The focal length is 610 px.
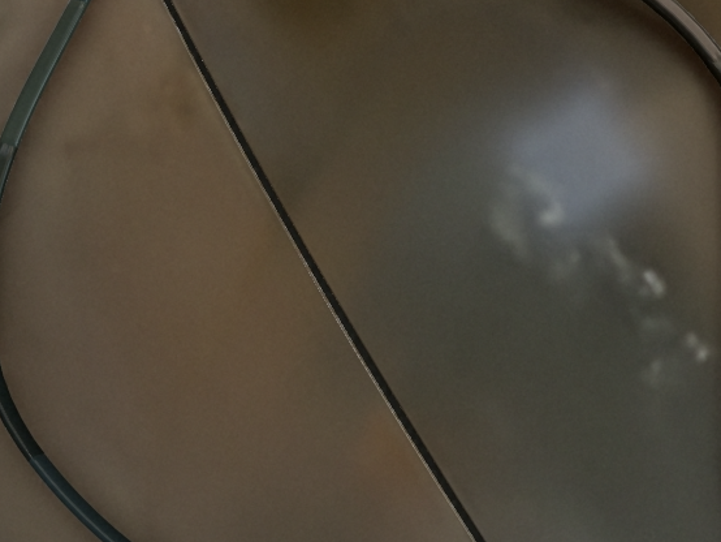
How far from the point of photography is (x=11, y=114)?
0.396 feet

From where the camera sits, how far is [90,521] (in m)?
0.11

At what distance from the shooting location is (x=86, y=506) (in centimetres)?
11.0

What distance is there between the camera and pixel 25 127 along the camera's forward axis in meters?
0.12

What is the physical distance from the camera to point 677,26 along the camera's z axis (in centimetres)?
10.2
